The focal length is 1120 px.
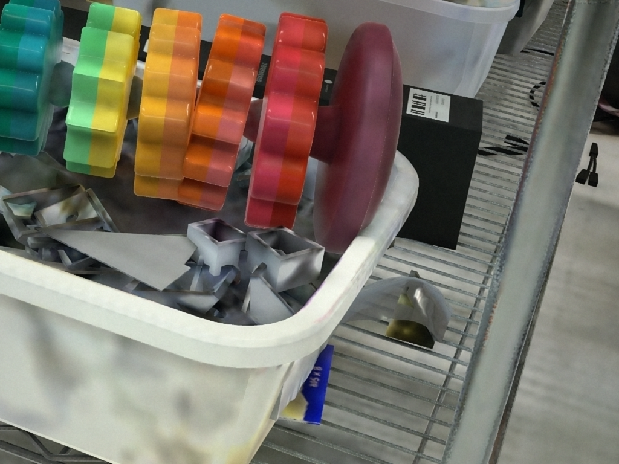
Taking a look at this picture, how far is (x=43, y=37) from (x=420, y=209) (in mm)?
416

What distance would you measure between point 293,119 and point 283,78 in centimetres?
2.6

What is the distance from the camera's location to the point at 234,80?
26.41 inches

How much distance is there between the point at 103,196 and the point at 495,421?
0.33 meters

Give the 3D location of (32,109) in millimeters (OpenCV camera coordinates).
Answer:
(-167, -74, 675)

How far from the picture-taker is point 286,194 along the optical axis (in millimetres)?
683

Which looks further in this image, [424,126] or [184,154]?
[424,126]

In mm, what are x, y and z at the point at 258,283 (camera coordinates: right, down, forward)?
(-28, 28, 622)

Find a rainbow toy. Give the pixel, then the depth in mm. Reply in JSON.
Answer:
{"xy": [352, 183], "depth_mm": 676}

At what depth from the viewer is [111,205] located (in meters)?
0.77

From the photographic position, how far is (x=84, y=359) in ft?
2.08

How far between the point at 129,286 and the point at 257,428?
0.13 meters

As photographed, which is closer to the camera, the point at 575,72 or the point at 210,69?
the point at 575,72

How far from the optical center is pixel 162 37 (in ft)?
2.23

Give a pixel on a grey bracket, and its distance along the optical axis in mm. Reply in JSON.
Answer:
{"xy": [291, 269], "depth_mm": 632}

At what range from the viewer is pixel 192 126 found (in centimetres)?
67.1

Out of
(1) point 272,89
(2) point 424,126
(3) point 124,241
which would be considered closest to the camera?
(3) point 124,241

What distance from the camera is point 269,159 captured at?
0.68 meters

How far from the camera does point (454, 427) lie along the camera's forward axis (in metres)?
0.62
